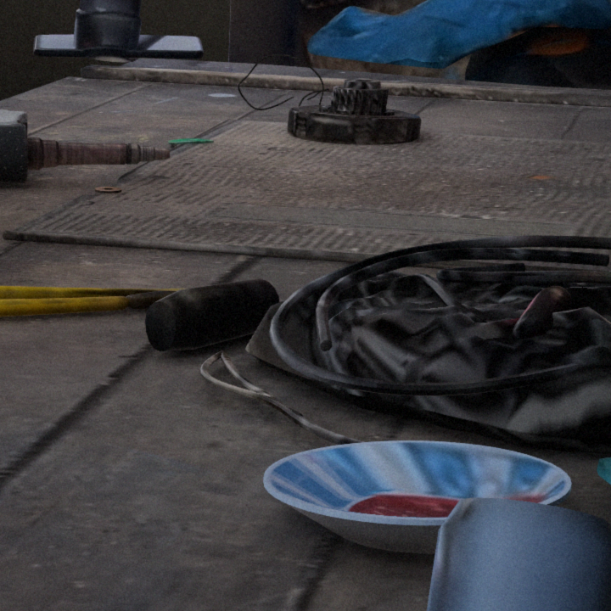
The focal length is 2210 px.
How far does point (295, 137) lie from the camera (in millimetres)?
1783

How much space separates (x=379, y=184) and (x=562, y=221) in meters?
0.17

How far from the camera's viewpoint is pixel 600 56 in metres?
2.39

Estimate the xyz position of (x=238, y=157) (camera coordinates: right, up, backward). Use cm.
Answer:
(-5.0, 11.2, -166.6)

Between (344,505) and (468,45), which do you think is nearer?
(344,505)

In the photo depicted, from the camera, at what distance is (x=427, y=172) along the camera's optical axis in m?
1.62

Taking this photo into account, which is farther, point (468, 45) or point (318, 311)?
point (468, 45)

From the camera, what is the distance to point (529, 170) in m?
1.65

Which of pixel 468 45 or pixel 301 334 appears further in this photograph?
pixel 468 45

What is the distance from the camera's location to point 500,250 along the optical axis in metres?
1.05

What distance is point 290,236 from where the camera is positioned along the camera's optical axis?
1350mm

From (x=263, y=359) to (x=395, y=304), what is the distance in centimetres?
6.6

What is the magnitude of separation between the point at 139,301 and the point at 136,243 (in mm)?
175

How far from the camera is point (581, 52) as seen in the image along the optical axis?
7.838ft

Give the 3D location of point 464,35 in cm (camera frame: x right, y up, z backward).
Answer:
(16.8, 28.5, -232.8)

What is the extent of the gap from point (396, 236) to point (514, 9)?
1.00m

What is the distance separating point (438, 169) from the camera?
1641 millimetres
